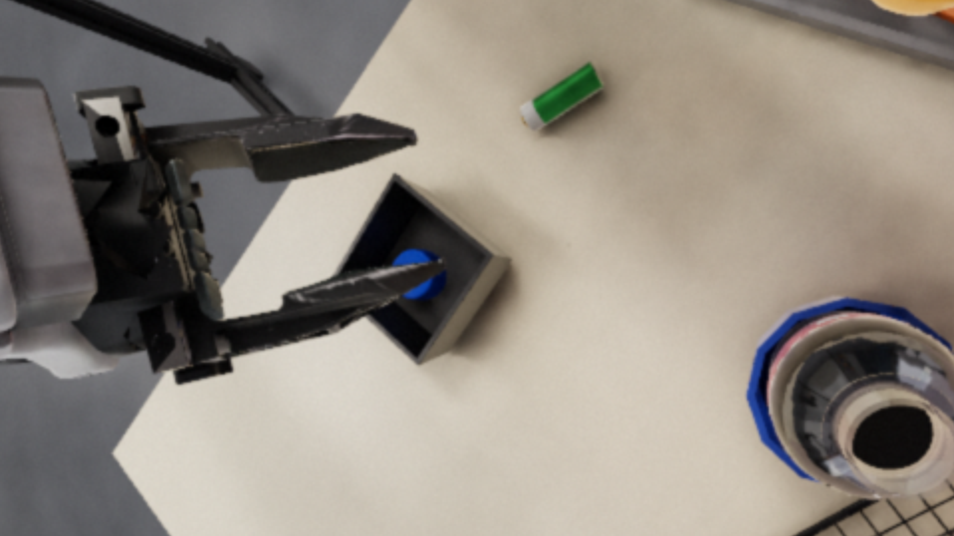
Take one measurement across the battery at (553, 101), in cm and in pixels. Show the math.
True size ~ 4.5 cm
Endpoints: (524, 122), (597, 73)
Apparent size = sqrt((597 - 524)**2 + (122 - 73)**2) = 88 px
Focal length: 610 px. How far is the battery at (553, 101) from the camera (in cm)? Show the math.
Depth = focal length * true size / apparent size = 610 * 4.5 / 88 = 31.2 cm
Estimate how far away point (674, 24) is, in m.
0.309
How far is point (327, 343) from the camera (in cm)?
40.3
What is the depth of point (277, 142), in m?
0.180
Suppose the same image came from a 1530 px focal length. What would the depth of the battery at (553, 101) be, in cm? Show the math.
Depth = focal length * true size / apparent size = 1530 * 4.5 / 88 = 78.2 cm
